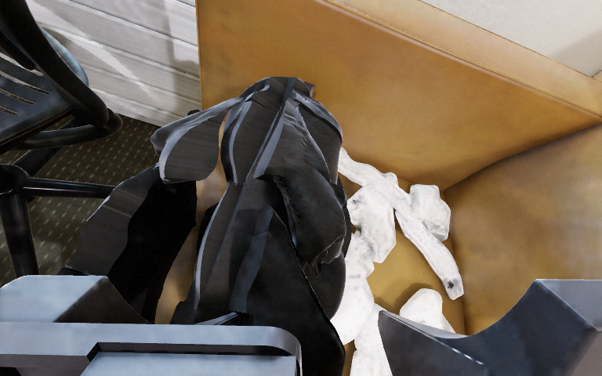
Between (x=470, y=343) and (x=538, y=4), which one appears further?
(x=538, y=4)

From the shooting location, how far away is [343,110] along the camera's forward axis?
1.309 feet

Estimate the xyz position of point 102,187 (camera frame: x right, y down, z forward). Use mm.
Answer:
(-503, -1, 646)

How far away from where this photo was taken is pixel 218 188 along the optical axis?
0.399m

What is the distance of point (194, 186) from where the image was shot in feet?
1.129

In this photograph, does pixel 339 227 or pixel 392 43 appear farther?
pixel 392 43

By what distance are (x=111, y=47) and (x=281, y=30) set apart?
0.461m

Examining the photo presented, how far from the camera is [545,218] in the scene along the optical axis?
1.126 feet

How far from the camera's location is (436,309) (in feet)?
1.211

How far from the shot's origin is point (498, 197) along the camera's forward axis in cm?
41.1

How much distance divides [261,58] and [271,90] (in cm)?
9.4

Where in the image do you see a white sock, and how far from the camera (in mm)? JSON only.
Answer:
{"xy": [395, 198], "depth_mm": 443}

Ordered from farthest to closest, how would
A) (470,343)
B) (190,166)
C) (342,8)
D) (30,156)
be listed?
1. (30,156)
2. (342,8)
3. (190,166)
4. (470,343)

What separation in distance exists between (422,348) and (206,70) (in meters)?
0.426

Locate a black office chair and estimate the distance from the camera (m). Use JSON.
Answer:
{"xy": [19, 27], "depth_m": 0.239}

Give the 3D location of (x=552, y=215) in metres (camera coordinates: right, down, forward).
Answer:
(0.333, 0.036, 0.338)

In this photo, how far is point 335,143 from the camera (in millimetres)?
274

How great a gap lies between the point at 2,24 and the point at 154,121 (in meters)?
0.507

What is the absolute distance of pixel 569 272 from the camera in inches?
11.76
